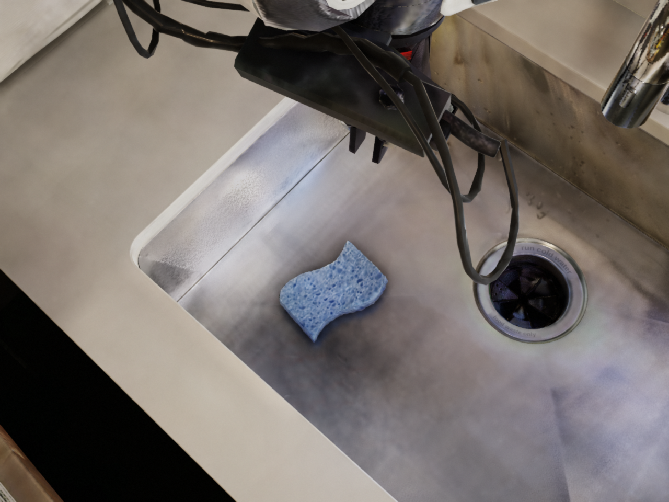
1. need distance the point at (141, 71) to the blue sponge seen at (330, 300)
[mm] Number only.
305
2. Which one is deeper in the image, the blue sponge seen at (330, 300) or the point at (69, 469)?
point at (69, 469)
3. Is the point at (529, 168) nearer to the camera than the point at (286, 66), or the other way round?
point at (286, 66)
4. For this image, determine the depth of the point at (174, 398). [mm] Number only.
563
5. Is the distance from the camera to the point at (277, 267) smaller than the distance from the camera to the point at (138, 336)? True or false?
false
